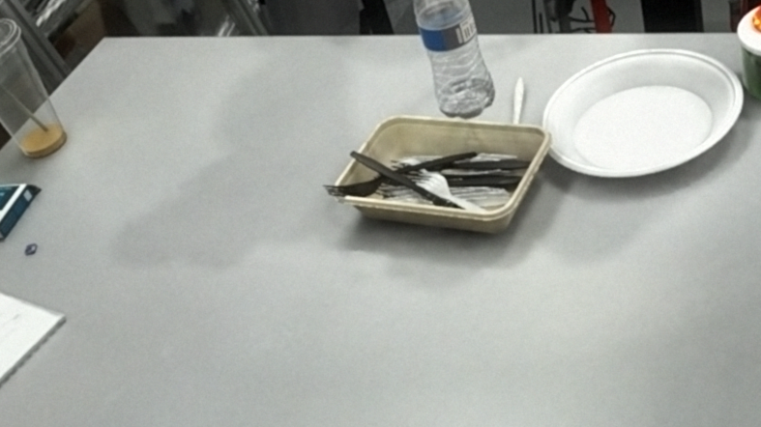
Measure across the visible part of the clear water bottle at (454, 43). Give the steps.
Real size ≈ 6.1 cm
Opposite edges: (425, 52), (477, 36)
Size in the image = √((477 - 425)² + (52 - 36)²) = 54 px
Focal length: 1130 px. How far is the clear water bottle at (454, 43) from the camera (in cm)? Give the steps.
Distance from the camera = focal length · real size / size in the image = 1130 · 6.1 / 54 = 127.6 cm
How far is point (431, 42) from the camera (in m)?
1.266
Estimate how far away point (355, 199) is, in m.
1.231
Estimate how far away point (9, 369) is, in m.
1.246
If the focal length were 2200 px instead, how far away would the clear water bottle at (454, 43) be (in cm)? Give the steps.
Distance from the camera = focal length · real size / size in the image = 2200 · 6.1 / 54 = 248.5 cm
